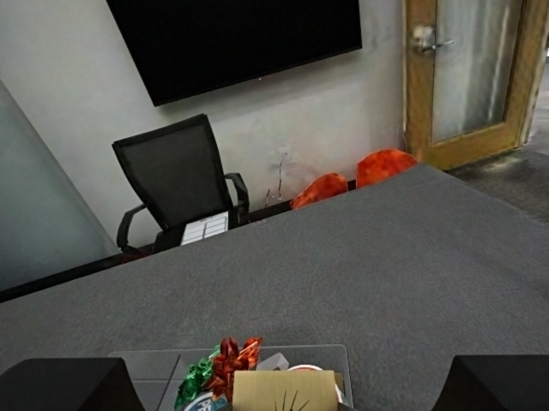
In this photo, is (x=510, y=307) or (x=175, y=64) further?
(x=175, y=64)

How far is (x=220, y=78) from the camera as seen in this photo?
1469 mm

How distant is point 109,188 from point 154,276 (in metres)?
1.45

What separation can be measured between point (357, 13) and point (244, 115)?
0.85 metres

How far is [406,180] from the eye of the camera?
2.241 feet

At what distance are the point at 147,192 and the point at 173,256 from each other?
2.381 ft

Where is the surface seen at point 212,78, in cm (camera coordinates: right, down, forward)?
(-34.6, -70.8, 146.2)

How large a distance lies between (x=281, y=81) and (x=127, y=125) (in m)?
0.99

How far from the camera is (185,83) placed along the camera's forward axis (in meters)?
1.45

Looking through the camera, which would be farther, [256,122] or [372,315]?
[256,122]

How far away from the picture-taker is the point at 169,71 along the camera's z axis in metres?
1.41

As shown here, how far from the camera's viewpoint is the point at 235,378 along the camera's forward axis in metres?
0.13

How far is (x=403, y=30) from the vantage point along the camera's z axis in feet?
5.14

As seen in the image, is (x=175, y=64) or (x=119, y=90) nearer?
(x=175, y=64)

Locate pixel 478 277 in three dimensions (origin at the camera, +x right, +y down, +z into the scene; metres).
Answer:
(0.306, 0.109, 0.395)

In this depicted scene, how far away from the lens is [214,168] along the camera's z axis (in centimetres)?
130.6

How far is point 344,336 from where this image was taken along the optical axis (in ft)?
1.22
